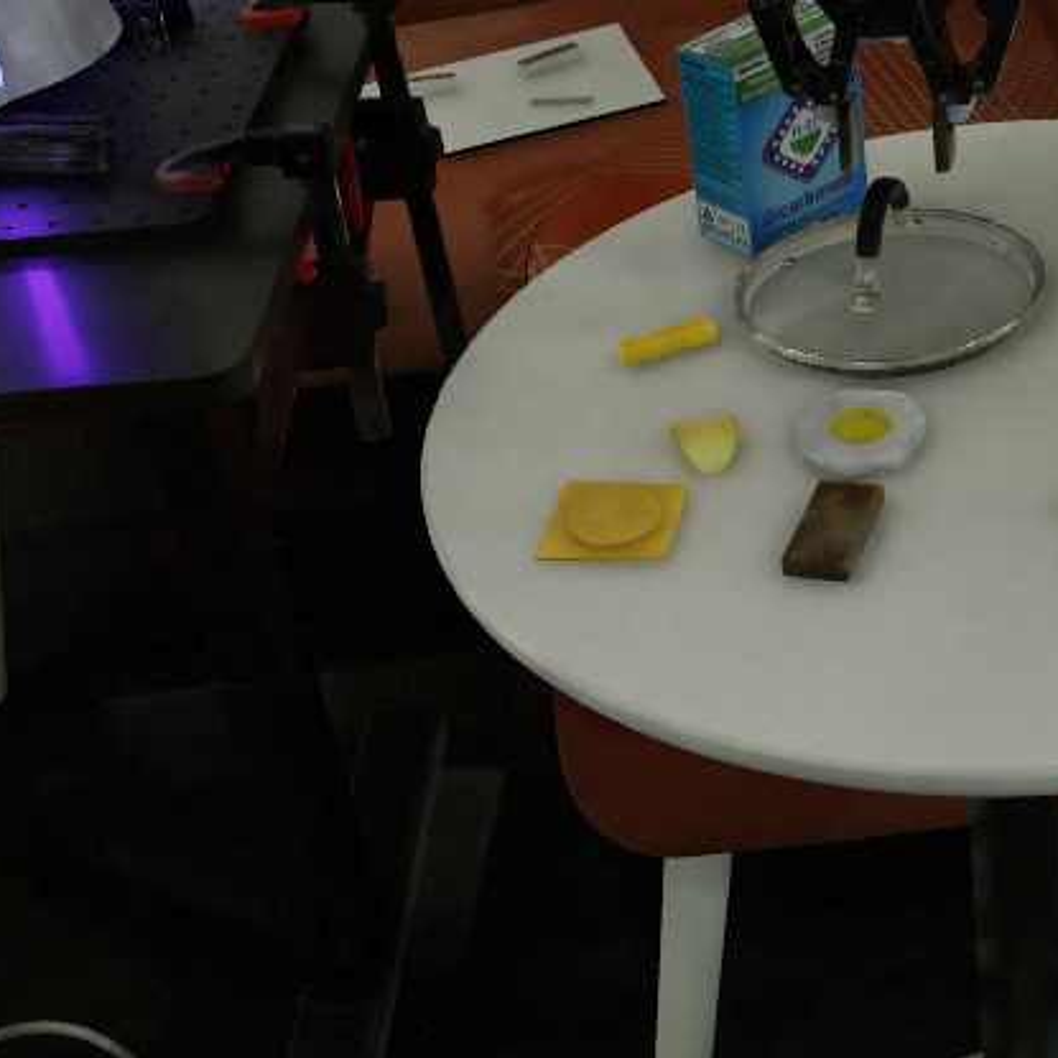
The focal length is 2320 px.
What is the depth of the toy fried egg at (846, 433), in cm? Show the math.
True size ~ 6.3 cm
Endpoints: (796, 433), (922, 433)
Size in pixels = 922 - 796 = 126 px
Distance from the camera = focal length * true size / size in pixels = 2320 * 6.3 / 126 = 116.0 cm
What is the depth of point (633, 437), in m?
1.207
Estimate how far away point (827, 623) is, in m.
1.057
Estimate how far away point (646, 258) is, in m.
1.359
